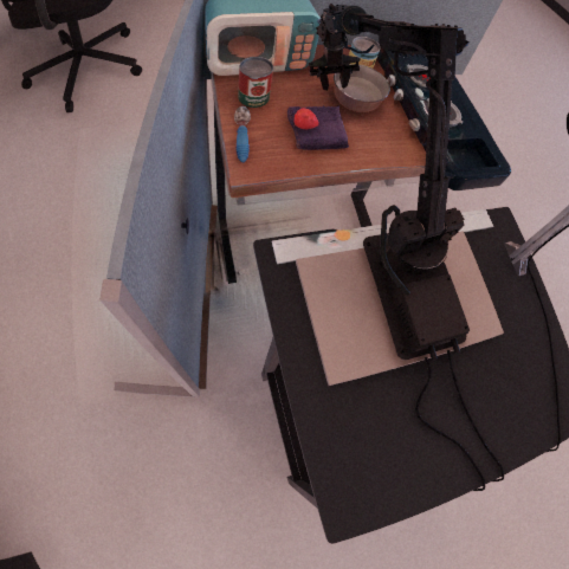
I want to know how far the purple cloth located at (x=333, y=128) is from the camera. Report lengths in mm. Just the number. 743
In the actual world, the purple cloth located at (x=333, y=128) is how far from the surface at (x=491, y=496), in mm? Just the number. 1299
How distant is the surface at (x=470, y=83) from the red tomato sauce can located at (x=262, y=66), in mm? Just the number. 1813
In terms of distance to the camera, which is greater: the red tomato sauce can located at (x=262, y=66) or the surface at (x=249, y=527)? surface at (x=249, y=527)
